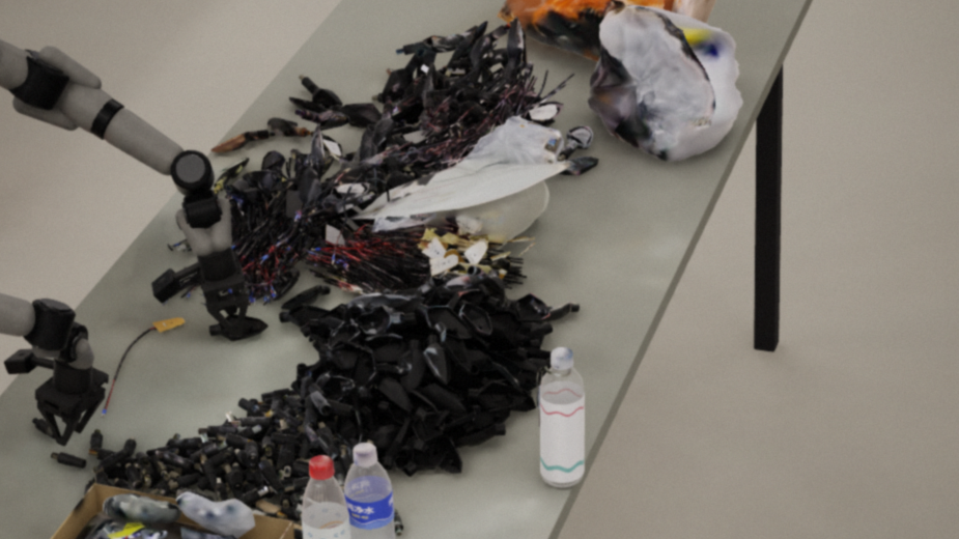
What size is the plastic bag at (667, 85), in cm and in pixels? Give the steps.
True span ~ 27.7 cm
Endpoints: (593, 72), (742, 98)
Span in the image = sqrt((742 - 593)**2 + (98 - 72)**2) = 151 px
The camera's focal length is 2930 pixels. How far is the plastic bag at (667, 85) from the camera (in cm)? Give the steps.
Depth = focal length * true span / span in the image = 2930 * 27.7 / 151 = 537.5 cm
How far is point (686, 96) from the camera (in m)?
5.11
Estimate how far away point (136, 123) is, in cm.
457.4
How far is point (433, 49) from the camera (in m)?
5.20
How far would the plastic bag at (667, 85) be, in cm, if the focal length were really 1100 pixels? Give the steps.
Depth = focal length * true span / span in the image = 1100 * 27.7 / 151 = 201.8 cm
